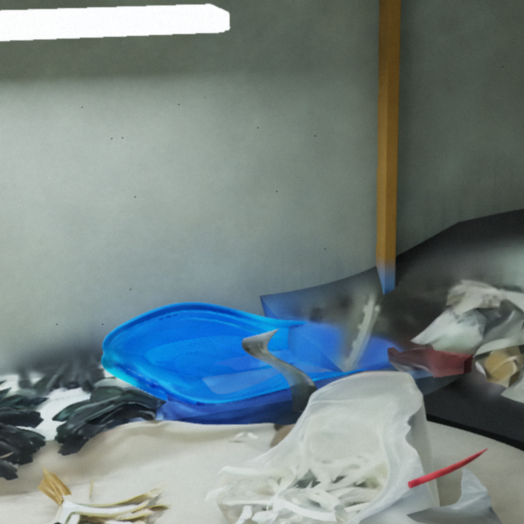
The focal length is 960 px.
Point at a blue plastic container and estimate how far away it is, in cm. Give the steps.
Pixel: (155, 352)
Opposite edges: (193, 404), (209, 303)
Span in pixels = sqrt((209 - 193)**2 + (404 - 303)**2) = 102 px
Physical span ~ 23.0 cm
Distance from the camera = focal length * physical span / span in pixels = 960 * 23.0 / 102 = 216.5 cm
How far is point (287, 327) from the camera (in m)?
2.263
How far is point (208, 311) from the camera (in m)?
2.169
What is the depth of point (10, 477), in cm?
191.4
